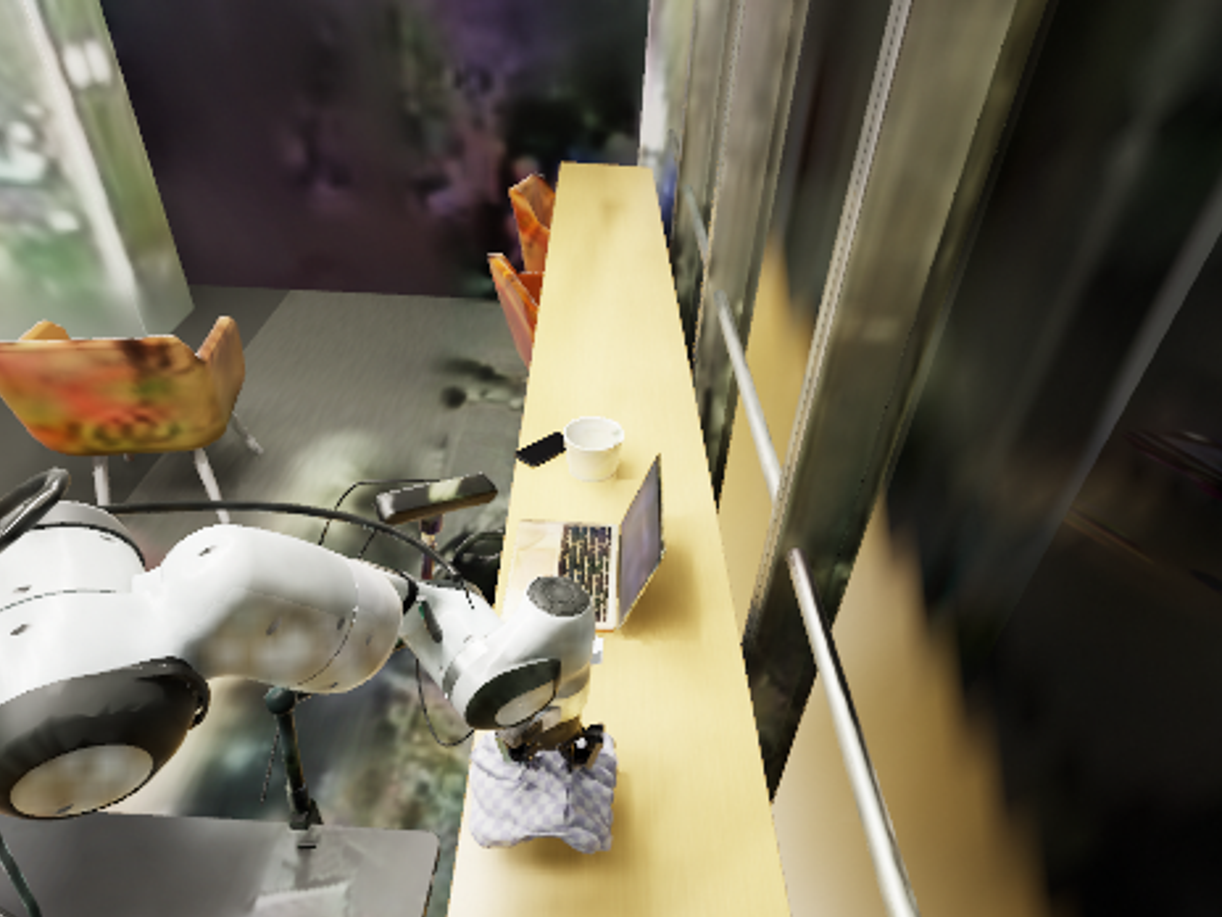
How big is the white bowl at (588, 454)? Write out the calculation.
Real size ≈ 12.4 cm
Edge pixels: (566, 449), (621, 449)
Size in the image = 621 - 566 = 55 px
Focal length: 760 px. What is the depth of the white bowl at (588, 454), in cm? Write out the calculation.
Depth = focal length * real size / size in the image = 760 * 12.4 / 55 = 171.3 cm
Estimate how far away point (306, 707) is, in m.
2.105
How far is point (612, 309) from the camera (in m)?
2.493
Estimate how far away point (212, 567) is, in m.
0.500
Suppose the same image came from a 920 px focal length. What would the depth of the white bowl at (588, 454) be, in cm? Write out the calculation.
Depth = focal length * real size / size in the image = 920 * 12.4 / 55 = 207.4 cm
